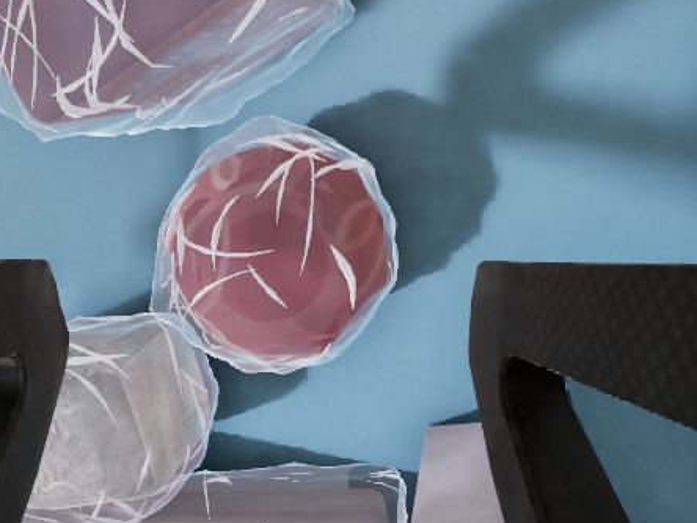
range the spot at <496, 316> to the spot at <29, 482> (cm): 5.3
estimated depth of the spot at <548, 340> (cm): 6.6
straight-line distance the spot at <548, 340> to the spot at <14, 368> (cm): 5.3
the spot at <463, 429>-the spot at <14, 368> closer to camera: spot at <14, 368>
depth of the spot at <30, 354> (cm): 7.8
the spot at <30, 354>–the spot at <2, 410> distance (cm): 0.6
camera depth of the spot at <496, 316> (cm): 8.1
